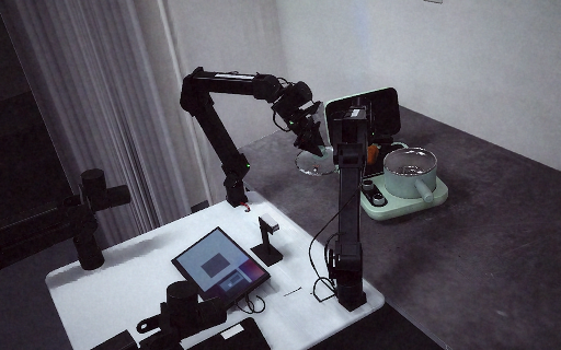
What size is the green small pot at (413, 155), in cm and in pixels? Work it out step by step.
Physical size: about 14.8 cm
Edge pixels: (384, 175), (435, 175)
Size in pixels = 435 - 384 = 51 px
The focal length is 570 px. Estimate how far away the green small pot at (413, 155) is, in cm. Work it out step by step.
Distance = focal length * physical size / size in pixels = 570 * 14.8 / 51 = 165.4 cm
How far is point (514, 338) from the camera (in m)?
1.30
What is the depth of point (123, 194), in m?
1.63
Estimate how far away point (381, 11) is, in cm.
223.6
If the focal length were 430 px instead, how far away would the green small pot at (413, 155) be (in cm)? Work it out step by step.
Distance = focal length * physical size / size in pixels = 430 * 14.8 / 51 = 124.8 cm
